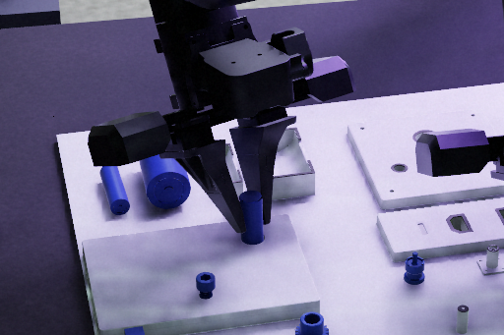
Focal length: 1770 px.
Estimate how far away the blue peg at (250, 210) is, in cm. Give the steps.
Real size ≈ 3.9 cm
Edges: (250, 190), (252, 244)
Apparent size = √((252 − 250)² + (244 − 190)²) = 54 px
Distance from the camera = focal length × real size / apparent size = 1770 × 3.9 / 54 = 127.8 cm
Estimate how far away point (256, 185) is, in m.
1.244
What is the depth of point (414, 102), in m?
1.436
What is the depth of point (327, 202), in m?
1.315
